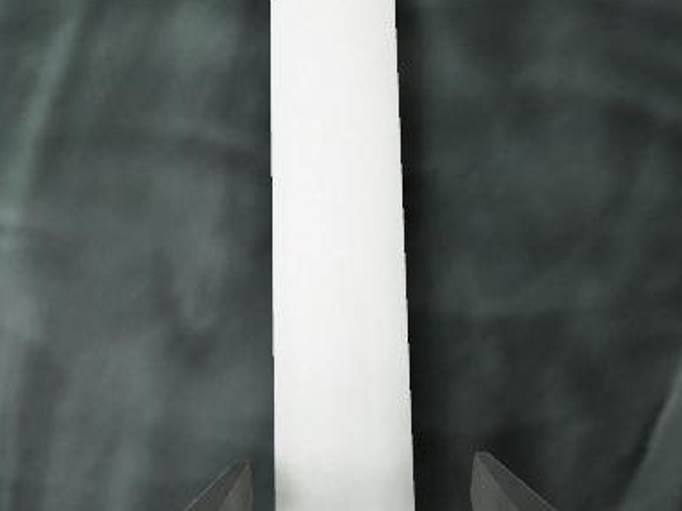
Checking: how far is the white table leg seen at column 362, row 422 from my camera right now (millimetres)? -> 90 millimetres
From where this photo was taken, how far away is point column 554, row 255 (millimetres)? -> 123 millimetres
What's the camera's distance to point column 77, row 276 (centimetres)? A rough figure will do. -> 12 centimetres
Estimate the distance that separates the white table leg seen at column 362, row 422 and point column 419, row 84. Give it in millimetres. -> 93 millimetres
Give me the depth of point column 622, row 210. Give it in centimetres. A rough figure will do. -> 12 centimetres
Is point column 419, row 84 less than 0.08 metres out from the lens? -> No
